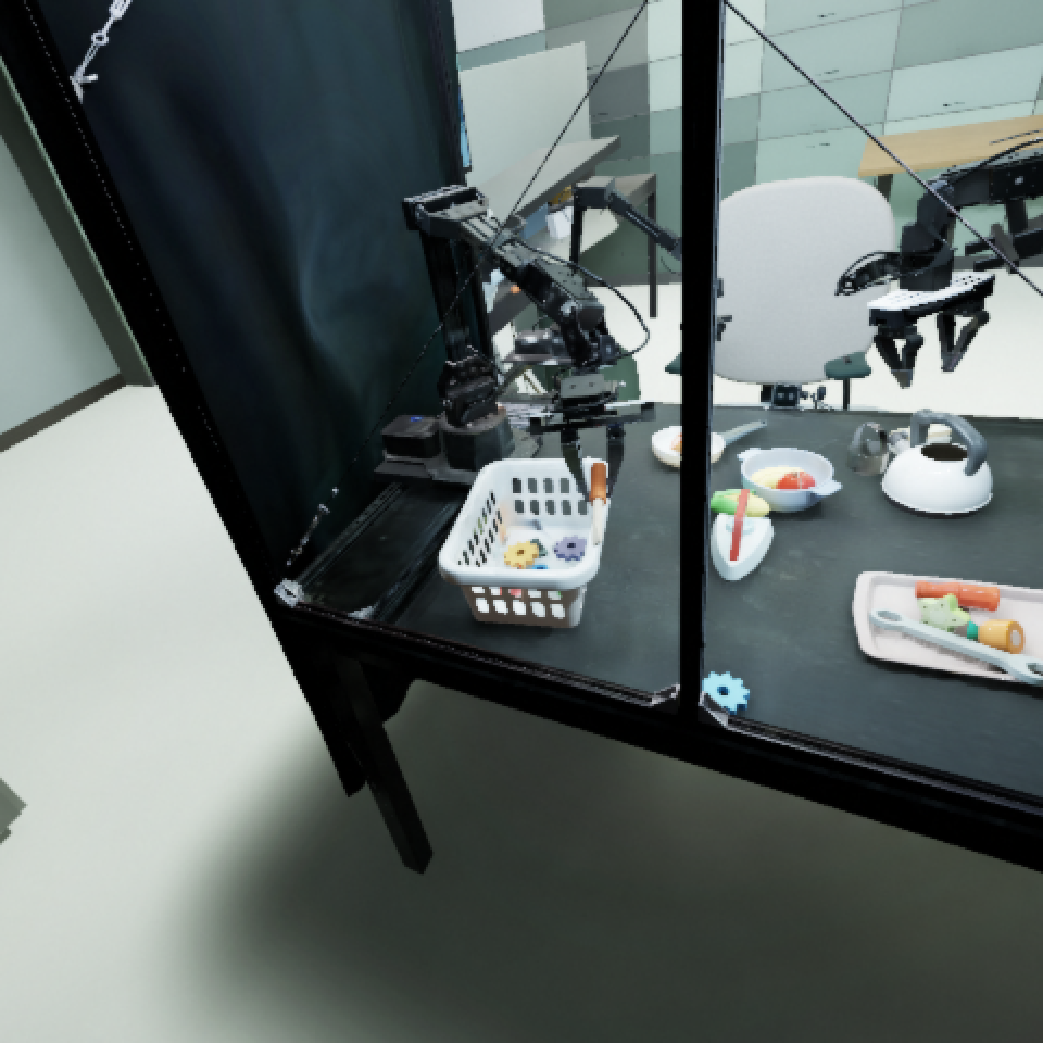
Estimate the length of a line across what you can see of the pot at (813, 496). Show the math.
Physical size ~ 12.9 cm
Edges: (743, 480), (832, 480)
Size in the image = 832 - 743 = 89 px
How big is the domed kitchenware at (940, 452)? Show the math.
Physical size ~ 14.2 cm
Edges: (933, 519), (945, 412)
Size in the image = sqrt((945 - 933)**2 + (519 - 412)**2) = 108 px
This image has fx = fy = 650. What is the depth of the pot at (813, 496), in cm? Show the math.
Distance from the camera = focal length * physical size / size in the image = 650 * 12.9 / 89 = 94.2 cm
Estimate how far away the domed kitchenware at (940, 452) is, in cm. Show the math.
Distance from the camera = focal length * physical size / size in the image = 650 * 14.2 / 108 = 85.5 cm
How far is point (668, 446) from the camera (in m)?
1.148
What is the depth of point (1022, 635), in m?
0.684
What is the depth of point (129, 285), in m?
0.736
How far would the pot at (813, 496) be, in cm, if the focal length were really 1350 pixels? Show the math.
Distance from the camera = focal length * physical size / size in the image = 1350 * 12.9 / 89 = 195.7 cm
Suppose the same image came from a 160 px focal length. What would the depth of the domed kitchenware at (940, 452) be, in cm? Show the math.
Distance from the camera = focal length * physical size / size in the image = 160 * 14.2 / 108 = 21.0 cm
